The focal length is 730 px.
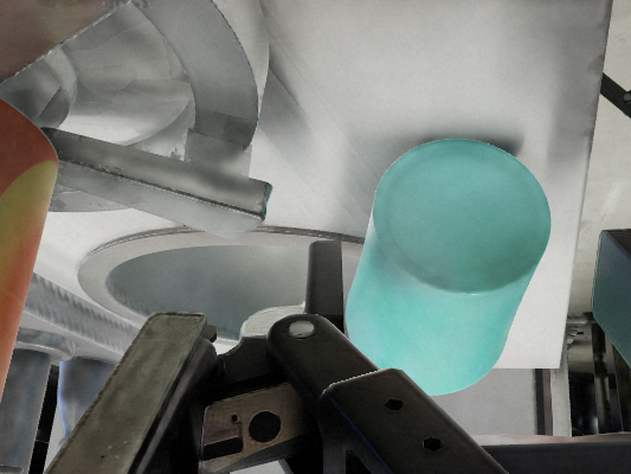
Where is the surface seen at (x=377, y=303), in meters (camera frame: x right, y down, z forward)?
(0.015, 0.016, 0.179)

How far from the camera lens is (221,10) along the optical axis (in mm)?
114

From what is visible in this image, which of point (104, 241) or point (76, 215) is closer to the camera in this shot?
point (76, 215)

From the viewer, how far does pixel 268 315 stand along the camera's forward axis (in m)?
0.136

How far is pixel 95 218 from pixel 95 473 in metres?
0.156

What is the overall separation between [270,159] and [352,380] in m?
0.095

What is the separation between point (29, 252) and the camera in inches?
4.89

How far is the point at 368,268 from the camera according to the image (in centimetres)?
17.5

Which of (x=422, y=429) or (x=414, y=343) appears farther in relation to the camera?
(x=414, y=343)

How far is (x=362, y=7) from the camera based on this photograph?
12.9 cm

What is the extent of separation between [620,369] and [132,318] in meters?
1.678

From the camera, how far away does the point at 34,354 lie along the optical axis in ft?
1.045

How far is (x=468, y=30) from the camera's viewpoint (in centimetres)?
13.3

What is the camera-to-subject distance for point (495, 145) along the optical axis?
0.561 feet

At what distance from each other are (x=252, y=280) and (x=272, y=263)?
1.3 centimetres

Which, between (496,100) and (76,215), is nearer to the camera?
(496,100)

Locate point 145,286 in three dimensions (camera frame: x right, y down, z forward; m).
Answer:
(-0.078, 0.022, 0.330)
